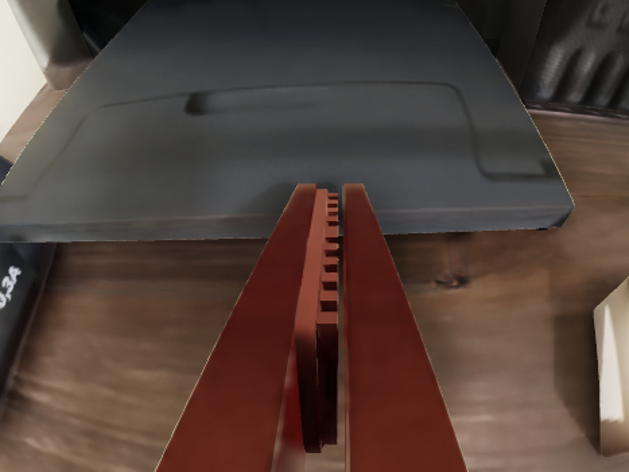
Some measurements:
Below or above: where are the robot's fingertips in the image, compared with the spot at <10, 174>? In the image, the robot's fingertips are below the spot at <10, 174>.
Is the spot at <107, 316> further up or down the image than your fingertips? In the image, the spot at <107, 316> appears further down.
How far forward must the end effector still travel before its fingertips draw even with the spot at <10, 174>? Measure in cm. 2.5cm.
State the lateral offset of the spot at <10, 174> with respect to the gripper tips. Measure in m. Just about 0.107m to the left.
